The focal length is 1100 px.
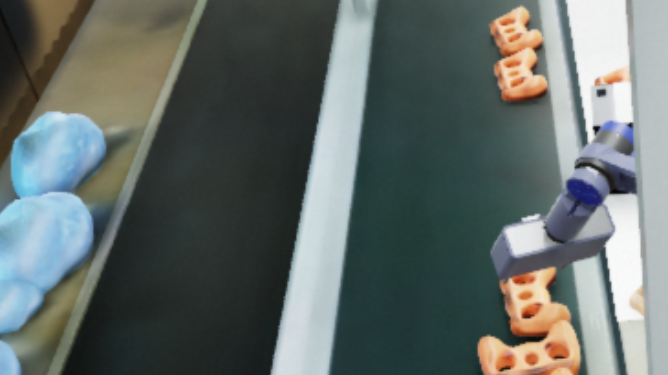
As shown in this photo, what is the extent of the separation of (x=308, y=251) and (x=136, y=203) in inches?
16.71

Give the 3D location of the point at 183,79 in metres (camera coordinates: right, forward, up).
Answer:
(-0.340, 2.500, 0.245)

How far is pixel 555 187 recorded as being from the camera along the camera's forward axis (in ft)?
6.233

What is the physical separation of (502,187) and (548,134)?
0.564 feet

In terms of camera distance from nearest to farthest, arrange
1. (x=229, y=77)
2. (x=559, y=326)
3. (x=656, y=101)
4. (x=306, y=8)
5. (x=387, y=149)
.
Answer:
(x=656, y=101) < (x=559, y=326) < (x=387, y=149) < (x=229, y=77) < (x=306, y=8)

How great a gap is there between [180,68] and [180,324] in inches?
34.93

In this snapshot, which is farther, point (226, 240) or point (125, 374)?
point (226, 240)

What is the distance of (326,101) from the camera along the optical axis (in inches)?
89.60

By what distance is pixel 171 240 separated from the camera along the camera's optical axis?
2012 millimetres

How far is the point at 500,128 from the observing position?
207.8cm

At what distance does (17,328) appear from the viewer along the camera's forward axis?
6.206ft

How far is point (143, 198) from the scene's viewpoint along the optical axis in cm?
214.3

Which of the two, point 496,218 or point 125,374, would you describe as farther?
point 496,218

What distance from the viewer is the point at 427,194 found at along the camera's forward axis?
6.431ft

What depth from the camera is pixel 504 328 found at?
165.2cm

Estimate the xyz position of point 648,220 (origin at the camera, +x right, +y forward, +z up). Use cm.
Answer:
(12.3, 42.7, -1.3)

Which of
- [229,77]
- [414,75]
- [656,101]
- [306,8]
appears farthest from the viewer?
[306,8]

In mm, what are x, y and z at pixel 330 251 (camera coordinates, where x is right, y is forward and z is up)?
(-6, 1876, -109)

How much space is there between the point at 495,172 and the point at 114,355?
735 millimetres

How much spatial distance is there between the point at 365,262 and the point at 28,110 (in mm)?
1656

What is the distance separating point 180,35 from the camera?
2680mm

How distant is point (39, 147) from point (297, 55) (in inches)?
24.28

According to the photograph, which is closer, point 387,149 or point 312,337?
point 312,337
